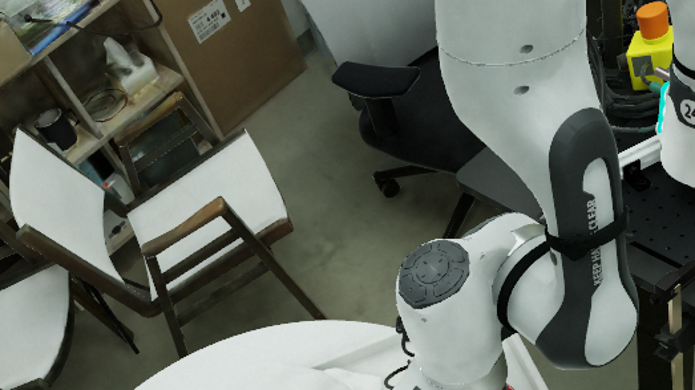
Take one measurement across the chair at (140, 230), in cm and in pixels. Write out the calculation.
True size ≈ 64.5 cm
Edge pixels: (43, 256), (281, 194)
Size in the image = sqrt((281 - 43)^2 + (256 - 194)^2) = 246 px
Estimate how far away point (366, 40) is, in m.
2.078
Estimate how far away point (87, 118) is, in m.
2.445
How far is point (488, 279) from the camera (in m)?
0.749
